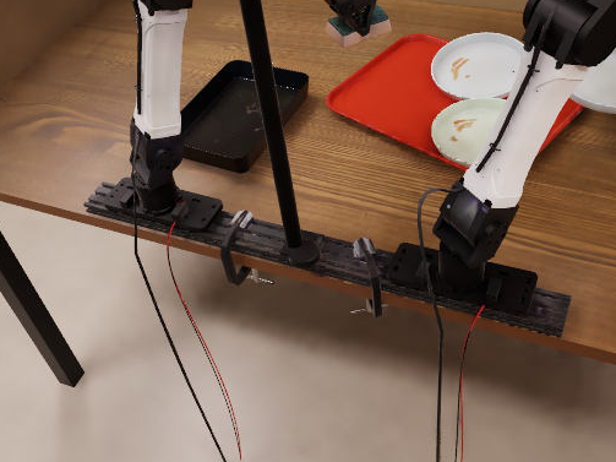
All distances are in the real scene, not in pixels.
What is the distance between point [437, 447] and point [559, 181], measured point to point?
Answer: around 1.6 feet
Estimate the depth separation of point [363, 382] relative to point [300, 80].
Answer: around 1.3 feet
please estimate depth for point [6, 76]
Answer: around 5.2 feet
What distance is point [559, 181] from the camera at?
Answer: around 3.9 feet
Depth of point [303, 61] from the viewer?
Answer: around 5.0 feet
